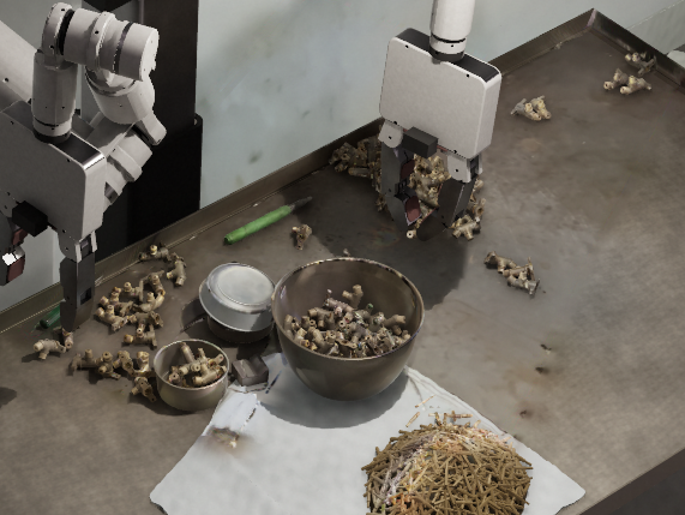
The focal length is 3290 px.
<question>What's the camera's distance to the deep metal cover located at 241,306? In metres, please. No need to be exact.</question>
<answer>4.4</answer>
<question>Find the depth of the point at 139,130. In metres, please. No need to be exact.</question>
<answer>4.2</answer>
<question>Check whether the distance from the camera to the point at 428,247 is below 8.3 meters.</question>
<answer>yes</answer>
